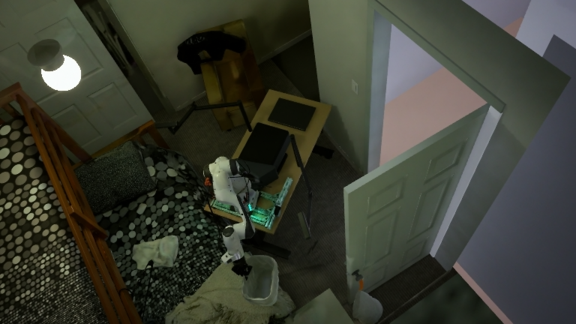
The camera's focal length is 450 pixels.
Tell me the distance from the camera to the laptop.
3.72 m

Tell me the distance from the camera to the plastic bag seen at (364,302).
3.17 m

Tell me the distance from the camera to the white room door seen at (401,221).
2.64 m

